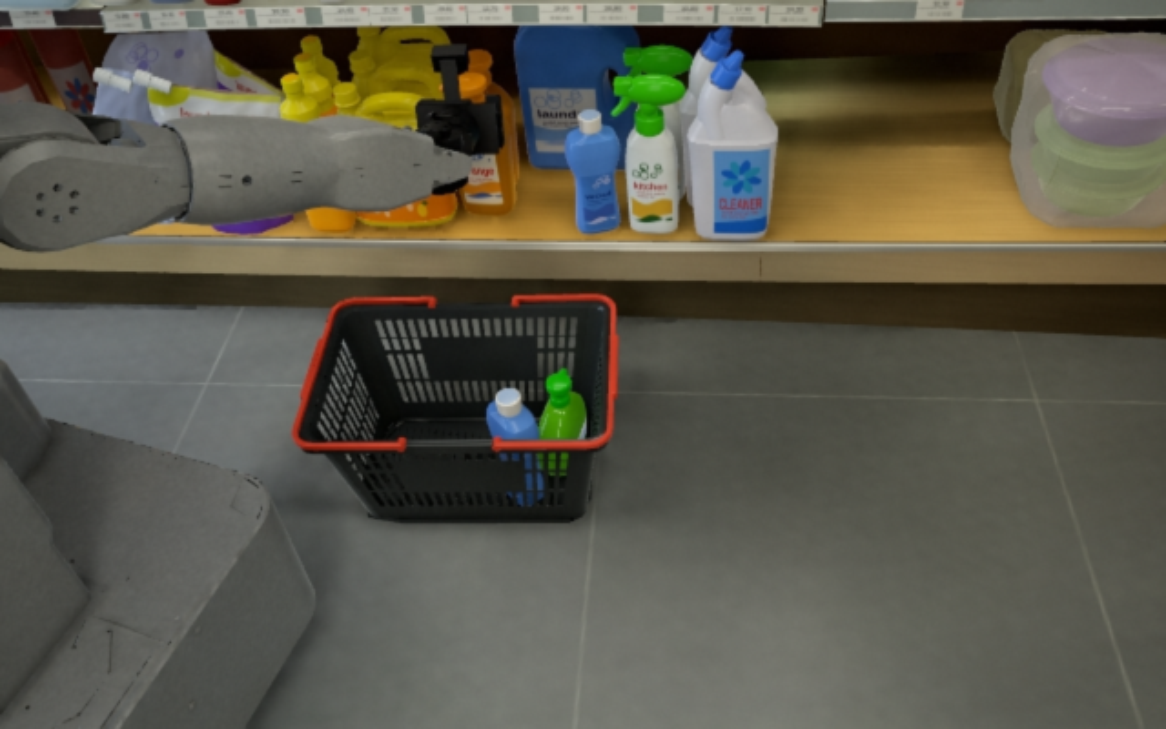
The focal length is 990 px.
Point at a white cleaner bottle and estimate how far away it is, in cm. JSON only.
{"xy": [726, 205], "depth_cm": 132.7}
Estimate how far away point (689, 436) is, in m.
1.35
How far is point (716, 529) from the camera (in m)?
1.24
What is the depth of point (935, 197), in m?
1.40
